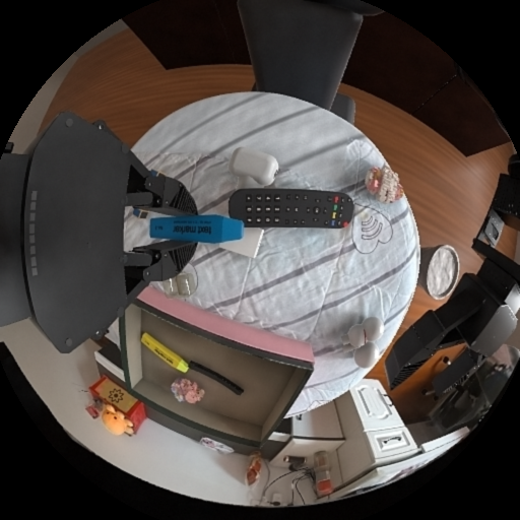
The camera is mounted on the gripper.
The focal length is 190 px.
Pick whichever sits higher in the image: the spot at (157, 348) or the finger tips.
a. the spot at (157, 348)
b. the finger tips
b.
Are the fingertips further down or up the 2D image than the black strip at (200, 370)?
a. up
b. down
a.
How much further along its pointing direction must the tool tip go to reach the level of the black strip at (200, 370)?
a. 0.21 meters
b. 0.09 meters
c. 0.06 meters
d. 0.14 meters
c.
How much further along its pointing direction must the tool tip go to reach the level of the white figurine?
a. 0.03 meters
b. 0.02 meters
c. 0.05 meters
c.
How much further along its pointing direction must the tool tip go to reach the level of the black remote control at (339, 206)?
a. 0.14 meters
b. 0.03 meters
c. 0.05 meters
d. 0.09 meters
c.
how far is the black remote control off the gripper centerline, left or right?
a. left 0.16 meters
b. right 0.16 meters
b.
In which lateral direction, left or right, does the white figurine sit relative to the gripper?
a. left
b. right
b.
